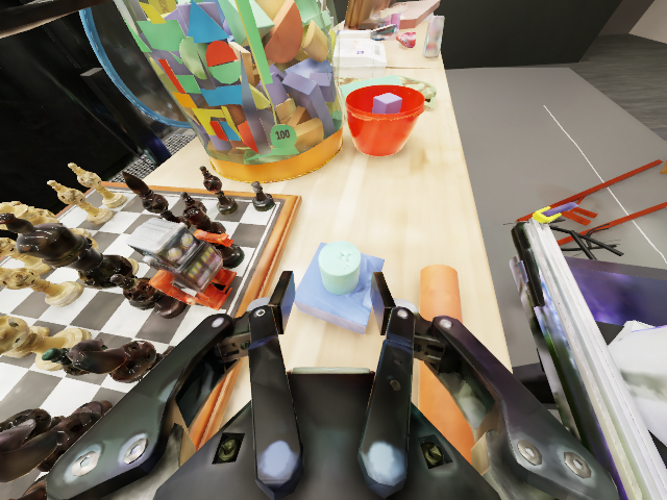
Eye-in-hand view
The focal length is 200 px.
From the viewpoint of this photo, point (275, 371) is 6.7 centimetres away.
Of point (154, 459) and the tan pawn @ (79, 198), the one with the larger depth is the tan pawn @ (79, 198).
The distance from the red plastic bowl @ (386, 129) to the dark brown bishop @ (159, 201) is 34.1 centimetres.
Measured point to point, the tan pawn @ (79, 198) and the mint green foam cylinder @ (343, 264) are 36.2 centimetres apart.
The distance from the camera to the red plastic bowl @ (386, 129) is 33.3 centimetres.
